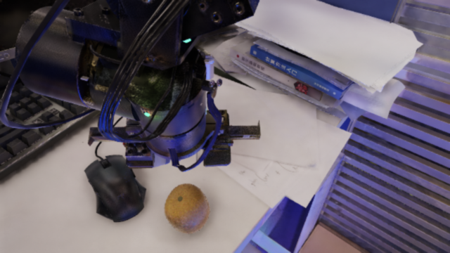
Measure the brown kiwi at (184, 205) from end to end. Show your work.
Physical span ~ 6.3 cm
Endpoints: (170, 192), (204, 225)
Apparent span = sqrt((204 - 170)**2 + (225 - 192)**2) = 47 px
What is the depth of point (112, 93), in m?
0.105
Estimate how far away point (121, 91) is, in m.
0.105
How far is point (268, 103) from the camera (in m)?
0.608
